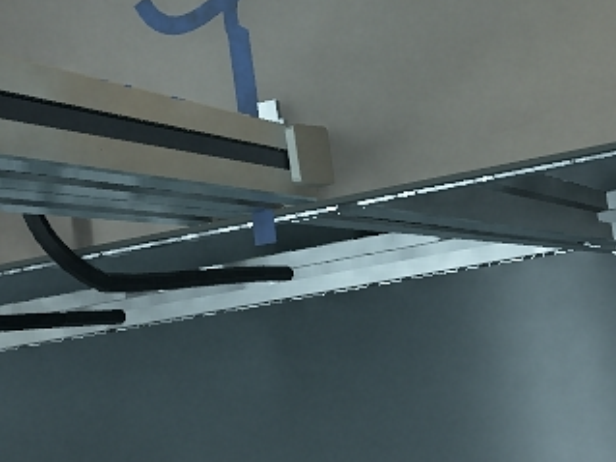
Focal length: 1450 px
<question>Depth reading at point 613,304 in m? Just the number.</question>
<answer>1.30</answer>
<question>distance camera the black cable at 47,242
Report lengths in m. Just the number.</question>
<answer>0.62</answer>
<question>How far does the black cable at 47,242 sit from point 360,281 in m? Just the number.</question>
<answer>0.62</answer>
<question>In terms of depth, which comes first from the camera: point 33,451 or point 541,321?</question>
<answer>point 541,321</answer>
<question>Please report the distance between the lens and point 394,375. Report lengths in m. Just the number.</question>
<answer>1.38</answer>
